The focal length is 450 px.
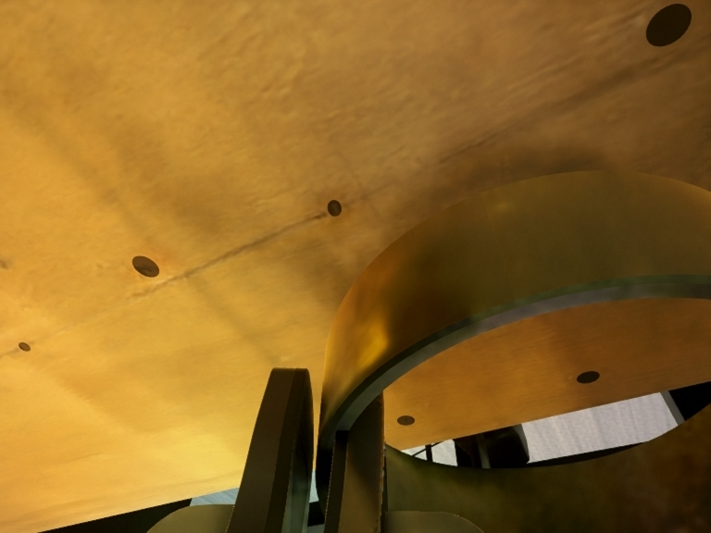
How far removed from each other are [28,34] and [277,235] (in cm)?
7.8

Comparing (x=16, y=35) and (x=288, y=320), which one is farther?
(x=288, y=320)

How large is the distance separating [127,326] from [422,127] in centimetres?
13.3

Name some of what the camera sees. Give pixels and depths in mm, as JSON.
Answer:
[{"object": "tape roll", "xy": [489, 244], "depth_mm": 59}]

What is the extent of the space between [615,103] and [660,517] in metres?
0.094

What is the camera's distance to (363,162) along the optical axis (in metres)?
0.126

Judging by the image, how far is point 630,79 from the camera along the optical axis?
10.9 cm

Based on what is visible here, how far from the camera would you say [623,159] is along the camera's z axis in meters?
0.122

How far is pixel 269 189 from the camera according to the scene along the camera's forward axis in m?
0.132

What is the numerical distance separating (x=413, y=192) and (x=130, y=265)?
9.8 centimetres

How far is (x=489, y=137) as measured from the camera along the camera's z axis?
0.392 ft

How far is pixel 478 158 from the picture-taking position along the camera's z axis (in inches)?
4.87

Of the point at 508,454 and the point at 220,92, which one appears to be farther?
the point at 508,454

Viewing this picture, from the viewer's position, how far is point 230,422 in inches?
8.59

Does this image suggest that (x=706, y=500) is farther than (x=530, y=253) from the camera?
Yes

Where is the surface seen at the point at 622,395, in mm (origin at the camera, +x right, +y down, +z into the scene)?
(113, 55, 193)

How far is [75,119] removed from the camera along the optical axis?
0.120 m

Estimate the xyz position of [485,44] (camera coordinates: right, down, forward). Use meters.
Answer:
(0.030, -0.051, 0.105)
